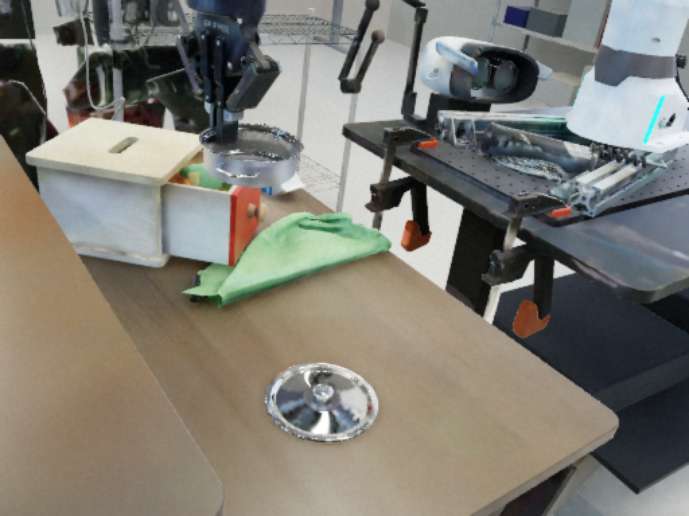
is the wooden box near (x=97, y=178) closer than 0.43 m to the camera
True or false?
false
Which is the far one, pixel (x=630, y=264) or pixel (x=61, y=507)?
pixel (x=630, y=264)
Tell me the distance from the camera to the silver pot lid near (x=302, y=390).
0.556 m
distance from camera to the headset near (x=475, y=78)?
1.063 m
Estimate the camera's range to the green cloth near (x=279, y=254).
0.747 m
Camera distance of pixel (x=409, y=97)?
1.153 m
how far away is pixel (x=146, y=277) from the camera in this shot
0.690 m
